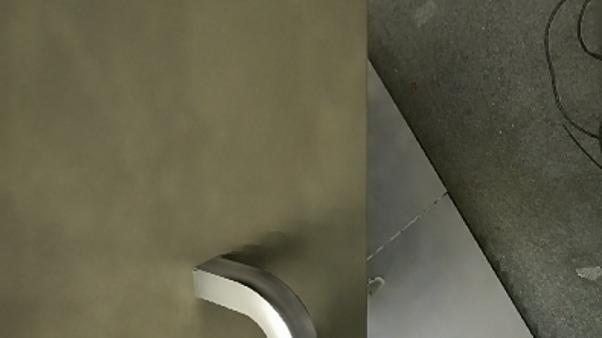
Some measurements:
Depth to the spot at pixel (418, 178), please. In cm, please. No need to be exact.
Estimated at 103cm.
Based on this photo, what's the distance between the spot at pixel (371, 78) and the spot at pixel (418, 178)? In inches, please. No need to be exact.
I get 11in.
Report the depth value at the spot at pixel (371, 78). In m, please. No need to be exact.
Depth: 1.12m.
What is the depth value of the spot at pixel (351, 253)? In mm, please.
Maybe 184mm.
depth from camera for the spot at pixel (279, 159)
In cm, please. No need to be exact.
Somewhere near 14cm.
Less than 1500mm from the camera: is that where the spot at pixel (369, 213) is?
yes
